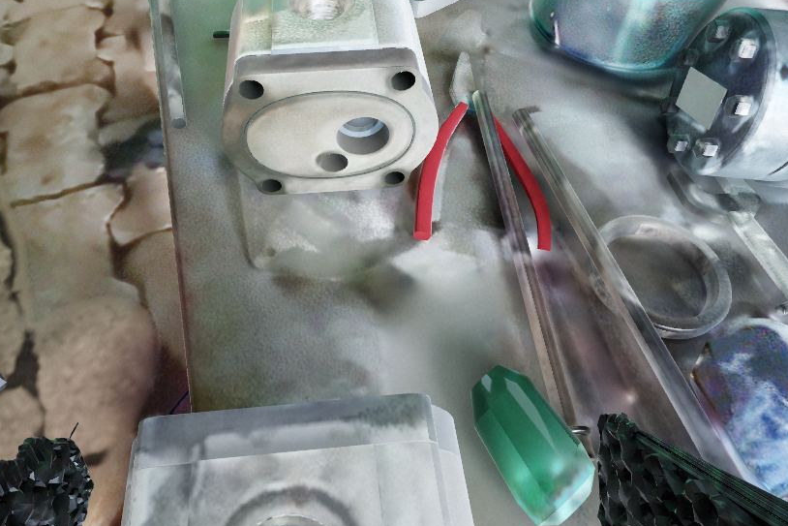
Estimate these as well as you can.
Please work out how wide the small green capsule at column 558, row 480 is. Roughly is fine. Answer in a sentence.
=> The small green capsule at column 558, row 480 is approximately 0.03 metres in width.
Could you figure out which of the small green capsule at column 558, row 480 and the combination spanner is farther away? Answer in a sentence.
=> Looking at the small green capsule at column 558, row 480 and the combination spanner, the one further back is the combination spanner.
